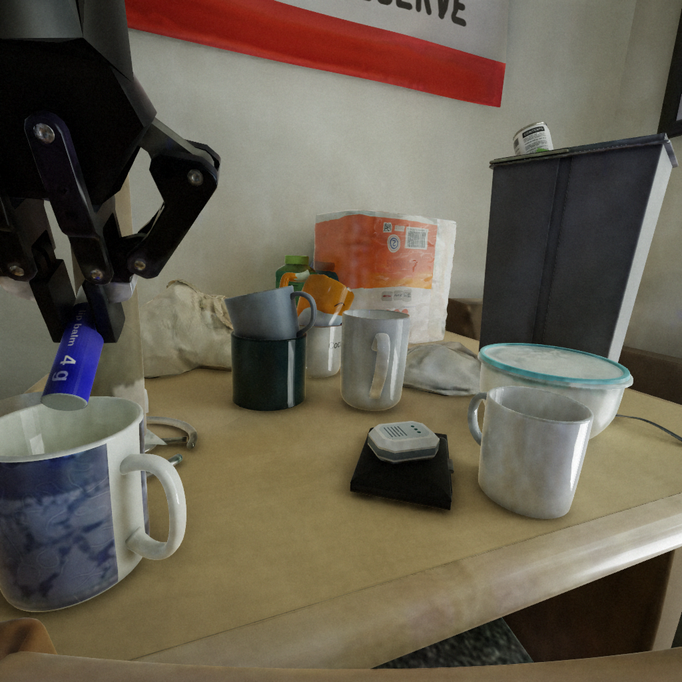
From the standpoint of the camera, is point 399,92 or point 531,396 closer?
point 531,396

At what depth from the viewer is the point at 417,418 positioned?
449 mm

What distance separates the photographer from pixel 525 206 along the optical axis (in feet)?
1.839

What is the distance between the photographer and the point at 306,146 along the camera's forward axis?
98.1 centimetres

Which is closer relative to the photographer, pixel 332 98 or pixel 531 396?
pixel 531 396

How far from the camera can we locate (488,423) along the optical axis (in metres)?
0.297

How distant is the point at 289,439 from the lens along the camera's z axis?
1.258 ft

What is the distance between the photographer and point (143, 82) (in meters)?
0.830

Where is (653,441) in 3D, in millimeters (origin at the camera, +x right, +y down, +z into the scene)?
(361, 116, 417)

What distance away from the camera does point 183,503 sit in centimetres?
20.2

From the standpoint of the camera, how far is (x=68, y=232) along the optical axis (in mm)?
139

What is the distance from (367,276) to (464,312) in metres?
0.480

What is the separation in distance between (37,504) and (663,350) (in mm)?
1599

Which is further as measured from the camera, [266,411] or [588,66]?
[588,66]

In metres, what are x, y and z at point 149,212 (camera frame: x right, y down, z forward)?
(-0.472, -0.316, 0.890)

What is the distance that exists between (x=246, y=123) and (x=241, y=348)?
0.750 meters

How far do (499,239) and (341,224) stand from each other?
0.319 meters
